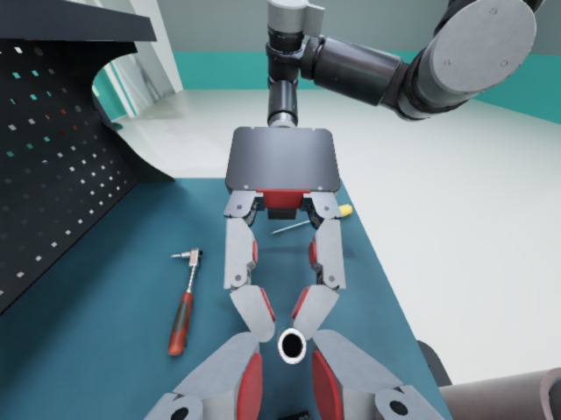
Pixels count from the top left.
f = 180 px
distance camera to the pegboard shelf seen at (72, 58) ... 17.3 inches.
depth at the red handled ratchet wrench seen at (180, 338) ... 11.7 inches.
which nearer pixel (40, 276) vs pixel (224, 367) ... Pixel (224, 367).
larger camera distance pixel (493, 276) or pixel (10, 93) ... Pixel (493, 276).
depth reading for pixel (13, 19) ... 8.1 inches.
